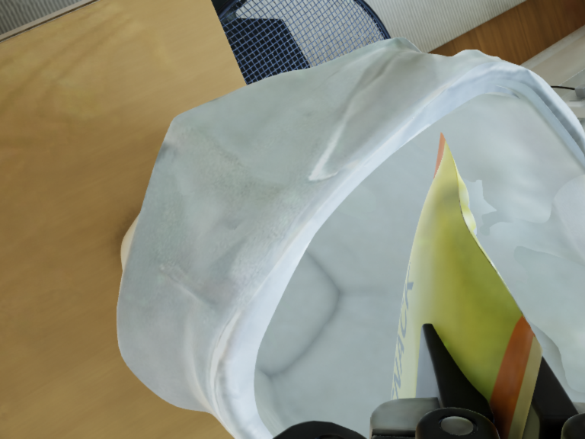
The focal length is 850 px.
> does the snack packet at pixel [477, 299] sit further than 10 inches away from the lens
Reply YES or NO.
NO
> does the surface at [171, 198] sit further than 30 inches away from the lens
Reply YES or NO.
NO
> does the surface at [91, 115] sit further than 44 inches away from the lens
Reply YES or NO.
NO
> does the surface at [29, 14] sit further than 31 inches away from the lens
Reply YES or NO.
YES
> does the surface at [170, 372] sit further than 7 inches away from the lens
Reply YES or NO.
YES
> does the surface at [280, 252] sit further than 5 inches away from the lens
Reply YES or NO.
YES
